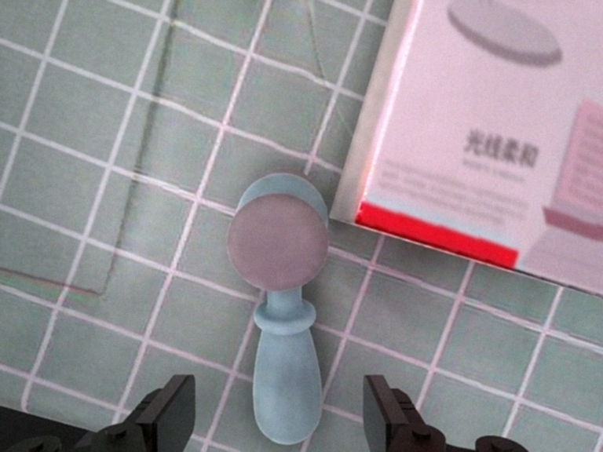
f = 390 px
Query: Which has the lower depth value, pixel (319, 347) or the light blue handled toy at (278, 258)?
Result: The light blue handled toy at (278, 258) is closer.
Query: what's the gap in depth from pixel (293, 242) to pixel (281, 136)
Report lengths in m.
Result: Close to 0.073 m.
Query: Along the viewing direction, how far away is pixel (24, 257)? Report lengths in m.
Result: Looks like 0.196 m.
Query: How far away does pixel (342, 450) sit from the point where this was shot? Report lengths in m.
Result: I'd estimate 0.199 m.
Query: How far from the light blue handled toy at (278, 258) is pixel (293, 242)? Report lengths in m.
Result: Straight line: 0.007 m.
